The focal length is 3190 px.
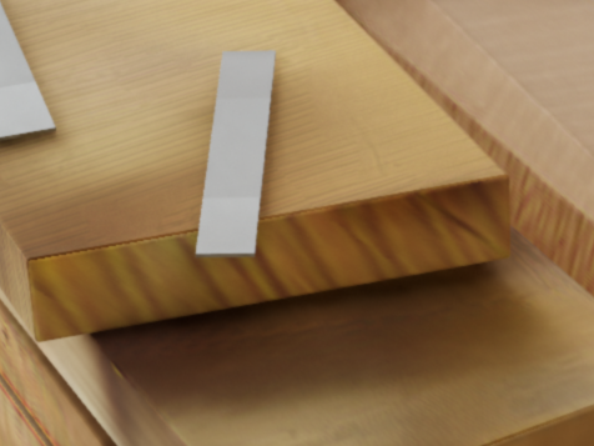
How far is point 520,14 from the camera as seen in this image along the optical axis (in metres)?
2.052

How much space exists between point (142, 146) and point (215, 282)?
75 mm

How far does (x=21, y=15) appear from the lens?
1394 millimetres

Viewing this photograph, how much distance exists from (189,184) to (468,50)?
76.8 cm

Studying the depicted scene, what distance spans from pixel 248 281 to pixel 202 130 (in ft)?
0.259

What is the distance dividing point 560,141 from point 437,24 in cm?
17.3

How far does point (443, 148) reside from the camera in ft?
4.175

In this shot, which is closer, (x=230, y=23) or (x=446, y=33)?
(x=230, y=23)

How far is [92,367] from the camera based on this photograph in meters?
1.265

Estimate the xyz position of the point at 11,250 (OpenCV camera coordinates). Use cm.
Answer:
(-11.1, 1.1, 124.3)

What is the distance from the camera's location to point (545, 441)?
1185mm

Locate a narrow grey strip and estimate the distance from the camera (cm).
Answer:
(230,237), 122.0 cm

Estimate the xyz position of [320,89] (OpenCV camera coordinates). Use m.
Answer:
(0.010, -0.055, 1.321)

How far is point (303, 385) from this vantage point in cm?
121.6

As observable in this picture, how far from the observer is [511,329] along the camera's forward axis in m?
1.245

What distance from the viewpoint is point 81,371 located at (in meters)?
1.285

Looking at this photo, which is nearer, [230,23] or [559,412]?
[559,412]

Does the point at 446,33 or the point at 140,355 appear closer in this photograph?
the point at 140,355
